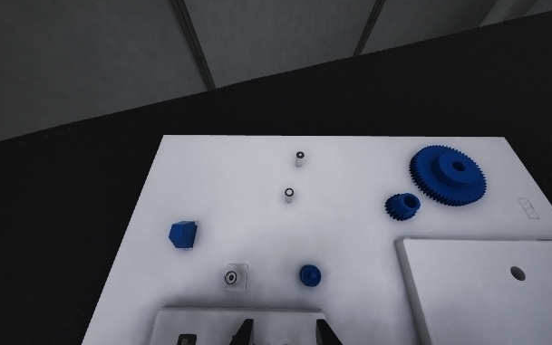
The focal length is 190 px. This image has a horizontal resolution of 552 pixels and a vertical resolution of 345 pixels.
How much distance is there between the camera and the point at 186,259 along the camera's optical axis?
154 millimetres

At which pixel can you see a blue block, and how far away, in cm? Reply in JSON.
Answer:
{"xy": [186, 234], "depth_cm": 14.5}

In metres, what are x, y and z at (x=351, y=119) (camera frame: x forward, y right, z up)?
(0.228, 0.094, 0.066)

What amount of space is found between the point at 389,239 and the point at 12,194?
0.365 metres

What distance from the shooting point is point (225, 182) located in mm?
186

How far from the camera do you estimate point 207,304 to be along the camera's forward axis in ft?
0.458

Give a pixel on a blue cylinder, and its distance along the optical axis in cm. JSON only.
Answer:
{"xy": [306, 277], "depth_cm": 13.3}

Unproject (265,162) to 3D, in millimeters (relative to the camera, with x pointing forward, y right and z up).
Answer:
(195, -11, 11)

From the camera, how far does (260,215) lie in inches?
6.66

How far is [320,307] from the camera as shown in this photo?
13.6 cm

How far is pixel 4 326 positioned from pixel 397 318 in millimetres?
287

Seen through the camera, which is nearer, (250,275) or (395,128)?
(250,275)

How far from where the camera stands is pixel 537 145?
202mm

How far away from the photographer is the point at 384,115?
0.752 ft

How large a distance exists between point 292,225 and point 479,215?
0.549ft

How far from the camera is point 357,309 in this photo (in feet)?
0.442

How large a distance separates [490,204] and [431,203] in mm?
54

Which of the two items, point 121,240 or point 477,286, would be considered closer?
point 477,286

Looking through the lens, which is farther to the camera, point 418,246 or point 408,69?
point 408,69
